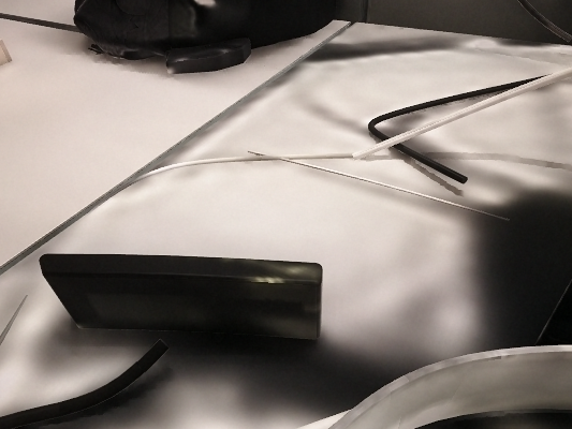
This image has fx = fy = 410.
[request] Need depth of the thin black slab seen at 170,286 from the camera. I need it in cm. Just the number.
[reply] 17.6
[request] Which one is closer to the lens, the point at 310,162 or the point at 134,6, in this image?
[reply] point at 310,162
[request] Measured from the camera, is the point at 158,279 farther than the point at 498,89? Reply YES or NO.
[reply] NO
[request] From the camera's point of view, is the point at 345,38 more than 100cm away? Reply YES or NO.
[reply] NO
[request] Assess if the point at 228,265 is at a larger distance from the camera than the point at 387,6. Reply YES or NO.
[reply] NO
